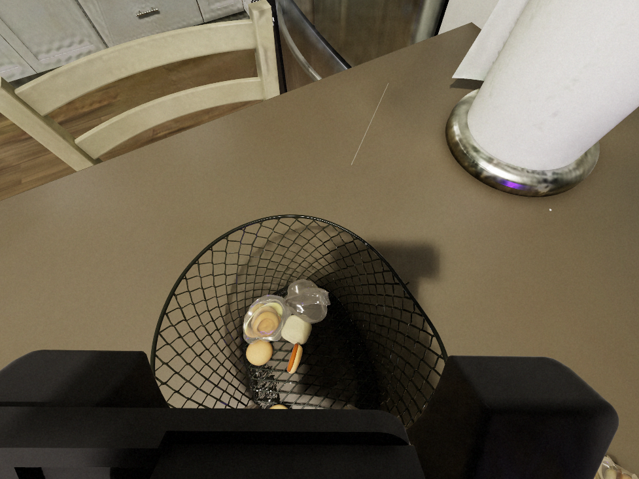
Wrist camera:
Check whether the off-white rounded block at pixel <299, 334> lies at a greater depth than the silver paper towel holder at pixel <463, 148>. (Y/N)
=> N
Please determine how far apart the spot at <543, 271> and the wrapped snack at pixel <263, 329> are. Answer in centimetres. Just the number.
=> 29.5
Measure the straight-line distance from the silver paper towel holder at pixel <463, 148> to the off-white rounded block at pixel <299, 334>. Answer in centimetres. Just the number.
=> 29.5
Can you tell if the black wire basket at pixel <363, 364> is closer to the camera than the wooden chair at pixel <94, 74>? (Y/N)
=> Y
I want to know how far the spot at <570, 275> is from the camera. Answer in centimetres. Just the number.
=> 31.1
